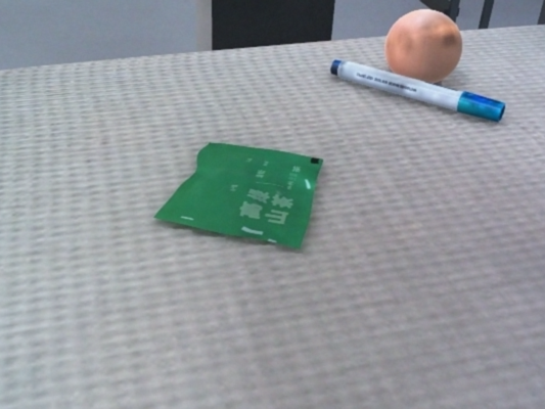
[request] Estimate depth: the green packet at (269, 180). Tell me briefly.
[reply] About 43.6 cm from the camera.
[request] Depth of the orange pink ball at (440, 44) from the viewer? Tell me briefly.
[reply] Looks like 53.4 cm.
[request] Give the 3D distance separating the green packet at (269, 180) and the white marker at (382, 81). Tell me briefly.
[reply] roughly 17.1 cm
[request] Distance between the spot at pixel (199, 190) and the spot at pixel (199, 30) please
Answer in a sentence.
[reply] They're about 49.0 cm apart.
